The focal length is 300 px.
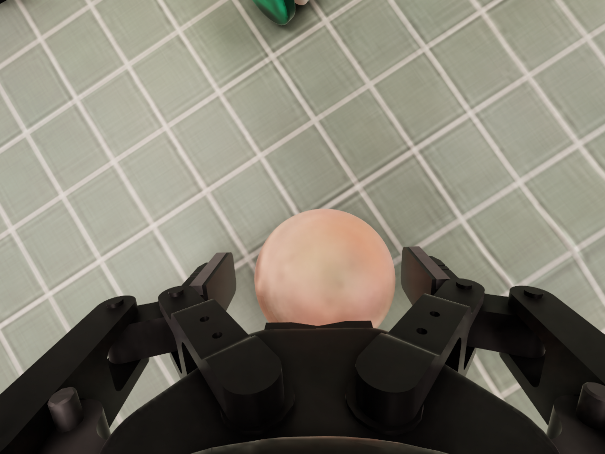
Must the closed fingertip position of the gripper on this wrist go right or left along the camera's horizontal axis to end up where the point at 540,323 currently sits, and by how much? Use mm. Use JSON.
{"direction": "right", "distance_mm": 56}

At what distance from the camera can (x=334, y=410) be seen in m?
0.058

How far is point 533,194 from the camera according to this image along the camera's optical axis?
169 millimetres

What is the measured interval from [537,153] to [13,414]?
23.4 cm

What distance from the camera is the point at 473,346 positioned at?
99 mm

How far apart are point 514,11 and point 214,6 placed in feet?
0.585

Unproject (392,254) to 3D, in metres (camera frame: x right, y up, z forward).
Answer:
(0.052, -0.016, 0.172)

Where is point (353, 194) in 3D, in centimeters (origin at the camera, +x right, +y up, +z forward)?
(3.0, 1.9, 17.4)

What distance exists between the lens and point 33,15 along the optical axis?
191mm

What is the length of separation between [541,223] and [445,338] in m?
0.144

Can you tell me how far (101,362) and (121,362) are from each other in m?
0.021

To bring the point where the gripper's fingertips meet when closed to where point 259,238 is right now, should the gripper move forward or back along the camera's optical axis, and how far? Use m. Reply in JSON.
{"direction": "forward", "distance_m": 0.023}

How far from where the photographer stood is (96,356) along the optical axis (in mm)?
79

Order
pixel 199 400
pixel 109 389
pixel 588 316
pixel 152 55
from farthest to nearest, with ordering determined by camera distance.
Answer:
pixel 152 55
pixel 588 316
pixel 109 389
pixel 199 400

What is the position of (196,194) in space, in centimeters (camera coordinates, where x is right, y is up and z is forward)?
(-6.4, 2.0, 18.0)

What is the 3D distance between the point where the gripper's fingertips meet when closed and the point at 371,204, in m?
0.050

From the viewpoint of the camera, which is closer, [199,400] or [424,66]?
[199,400]

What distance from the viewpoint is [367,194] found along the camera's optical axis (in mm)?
174

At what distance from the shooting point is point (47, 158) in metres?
0.186

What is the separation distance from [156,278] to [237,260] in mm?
50

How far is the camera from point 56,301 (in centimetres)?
18.2

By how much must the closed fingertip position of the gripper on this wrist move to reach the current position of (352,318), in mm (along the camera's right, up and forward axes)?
(12, -16, -41)

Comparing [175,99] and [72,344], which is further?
[175,99]

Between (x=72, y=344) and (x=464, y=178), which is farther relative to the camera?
(x=464, y=178)

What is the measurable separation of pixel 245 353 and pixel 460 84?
0.187 m

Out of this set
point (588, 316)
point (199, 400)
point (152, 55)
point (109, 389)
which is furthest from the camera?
point (152, 55)

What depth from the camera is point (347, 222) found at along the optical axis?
12.4 centimetres
